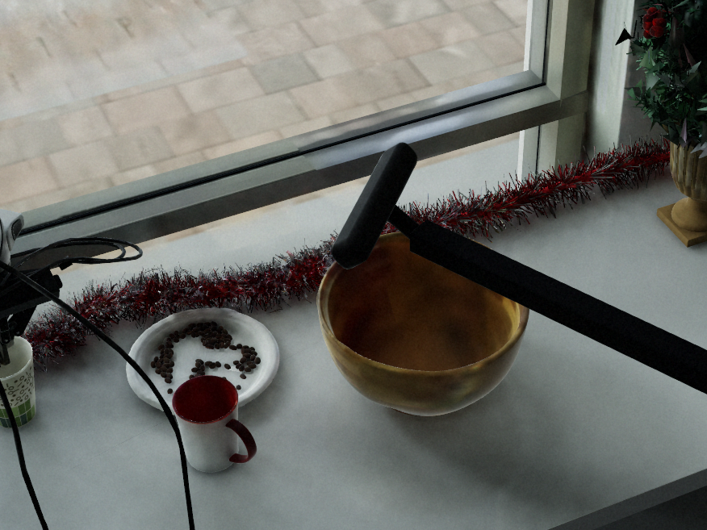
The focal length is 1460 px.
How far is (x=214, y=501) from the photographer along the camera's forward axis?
1.957m

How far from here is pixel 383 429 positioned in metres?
2.045

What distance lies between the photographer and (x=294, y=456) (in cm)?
201.2

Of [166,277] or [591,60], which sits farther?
[591,60]

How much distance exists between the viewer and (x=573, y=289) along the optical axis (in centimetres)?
138.4

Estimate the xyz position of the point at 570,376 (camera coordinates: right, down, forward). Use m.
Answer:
(0.314, 0.162, 2.113)

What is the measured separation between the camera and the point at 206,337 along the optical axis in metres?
2.180

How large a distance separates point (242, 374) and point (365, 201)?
2.438ft

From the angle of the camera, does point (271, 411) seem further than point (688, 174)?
No

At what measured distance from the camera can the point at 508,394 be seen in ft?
6.853

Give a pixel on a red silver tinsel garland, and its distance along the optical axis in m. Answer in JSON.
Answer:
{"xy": [292, 277], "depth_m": 2.236}

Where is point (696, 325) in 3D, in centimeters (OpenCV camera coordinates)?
(51.5, 9.1, 218.5)

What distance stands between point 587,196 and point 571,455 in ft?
1.875

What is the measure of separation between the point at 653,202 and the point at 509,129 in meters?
0.288

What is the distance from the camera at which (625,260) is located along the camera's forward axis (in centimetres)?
230.0

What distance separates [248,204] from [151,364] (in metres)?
0.367

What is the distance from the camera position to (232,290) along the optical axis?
2218 mm

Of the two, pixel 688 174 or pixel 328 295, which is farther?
pixel 688 174
